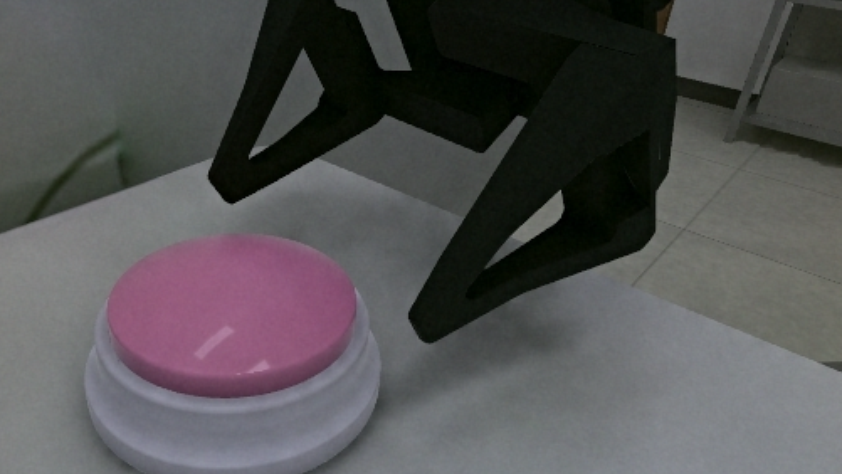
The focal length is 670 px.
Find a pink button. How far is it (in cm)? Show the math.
Location: (257, 315)
Opposite edges: (87, 361), (381, 361)
Apparent size = 381 - 87 = 294 px
Physical size: about 8.4 cm
Distance = focal length * physical size / apparent size = 670 * 8.4 / 294 = 19.1 cm
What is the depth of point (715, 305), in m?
1.592
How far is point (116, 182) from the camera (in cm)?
34.5
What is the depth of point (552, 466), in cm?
18.8
